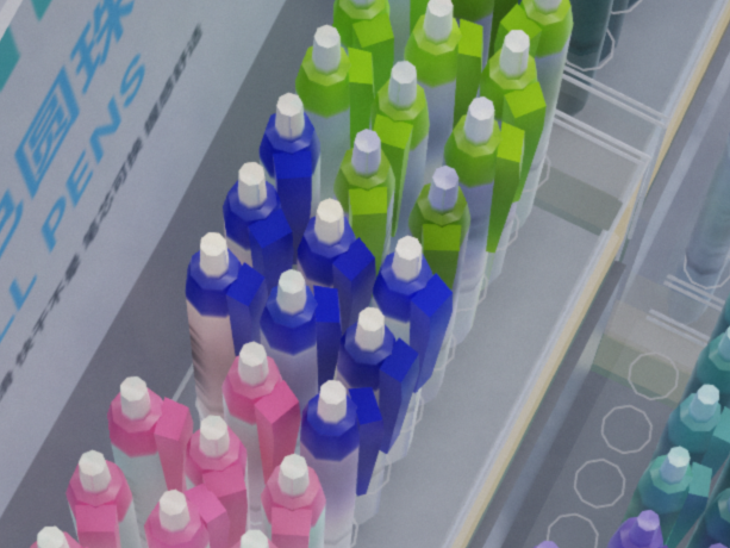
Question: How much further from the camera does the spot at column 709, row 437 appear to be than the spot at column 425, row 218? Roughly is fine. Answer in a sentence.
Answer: Taking the spot at column 425, row 218 as the reference, the spot at column 709, row 437 is farther away by 4 inches.

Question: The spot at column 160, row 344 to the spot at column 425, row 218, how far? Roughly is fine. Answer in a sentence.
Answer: The segment joining the spot at column 160, row 344 and the spot at column 425, row 218 has a length of 3 inches.

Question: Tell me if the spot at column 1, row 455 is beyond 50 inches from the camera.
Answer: nope

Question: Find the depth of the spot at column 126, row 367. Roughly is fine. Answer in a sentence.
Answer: Along the camera's viewing axis, the spot at column 126, row 367 is 23 inches out.

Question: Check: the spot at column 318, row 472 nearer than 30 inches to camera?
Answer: yep

